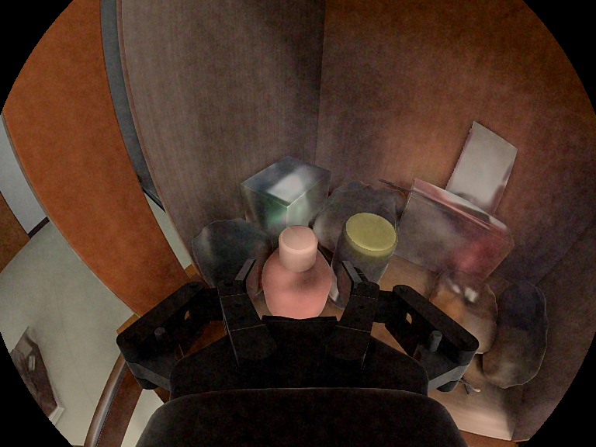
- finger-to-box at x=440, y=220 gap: 8 in.
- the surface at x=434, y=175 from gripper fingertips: 10 in.
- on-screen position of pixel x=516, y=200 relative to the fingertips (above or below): Above.
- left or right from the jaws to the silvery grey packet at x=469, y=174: Right.
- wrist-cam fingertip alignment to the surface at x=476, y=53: 9 in right, 9 in up.
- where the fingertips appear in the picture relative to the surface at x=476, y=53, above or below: Below.
